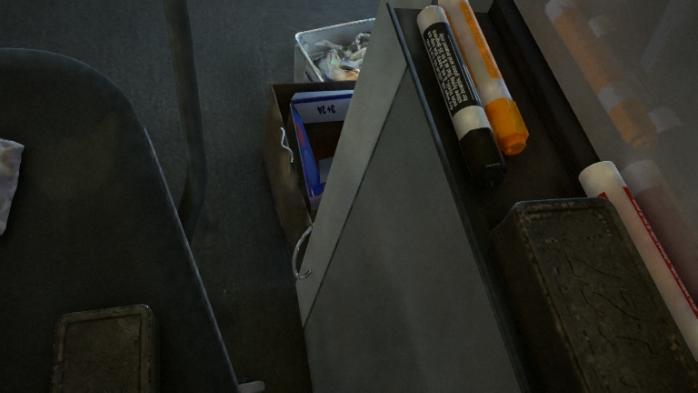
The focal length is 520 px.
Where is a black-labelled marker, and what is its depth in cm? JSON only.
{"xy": [434, 35], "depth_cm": 28.8}
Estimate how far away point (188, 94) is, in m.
0.365
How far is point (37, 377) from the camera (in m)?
0.298
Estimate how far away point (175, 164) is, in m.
1.274
